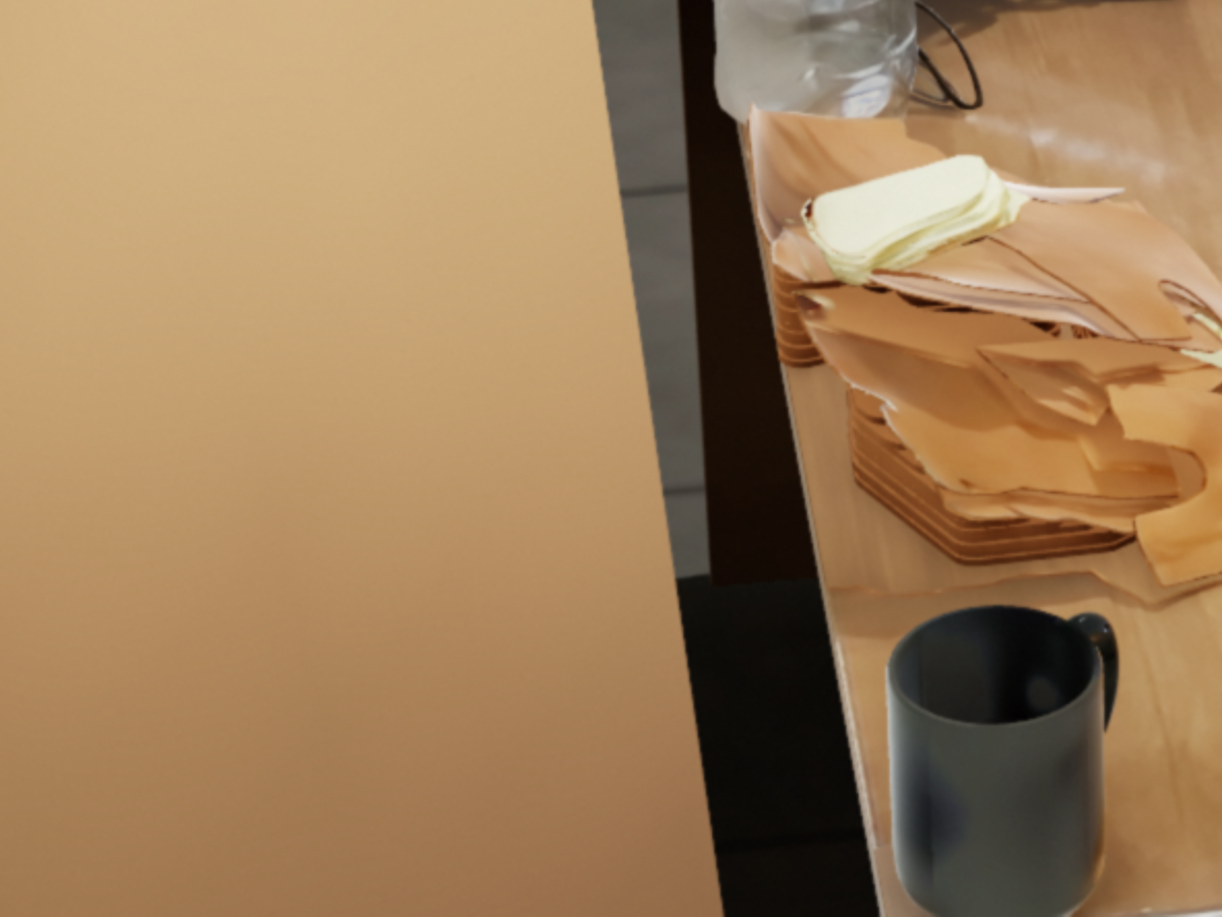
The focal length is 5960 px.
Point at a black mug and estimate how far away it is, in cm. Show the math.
Pixel: (1026, 767)
Edge pixels: (890, 761), (1104, 761)
Size in the image = 1104 - 890 = 214 px
True size ≈ 8.4 cm
Depth = focal length · true size / size in the image = 5960 · 8.4 / 214 = 233.9 cm
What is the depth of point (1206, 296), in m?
2.691
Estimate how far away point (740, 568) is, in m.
3.889
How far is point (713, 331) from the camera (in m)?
3.797
